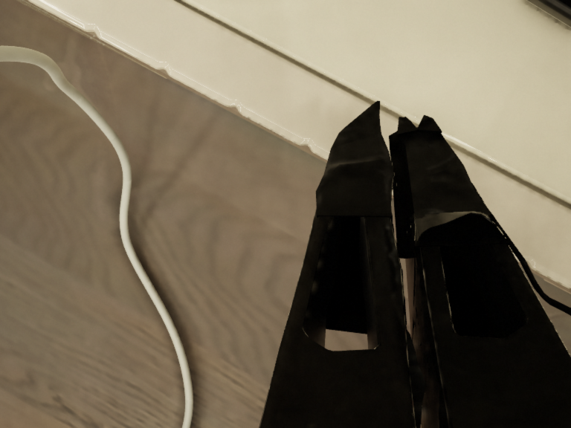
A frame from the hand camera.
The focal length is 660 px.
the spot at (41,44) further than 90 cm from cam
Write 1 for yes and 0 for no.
0

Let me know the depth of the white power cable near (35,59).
35 cm.

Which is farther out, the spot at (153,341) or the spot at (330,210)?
The spot at (153,341).

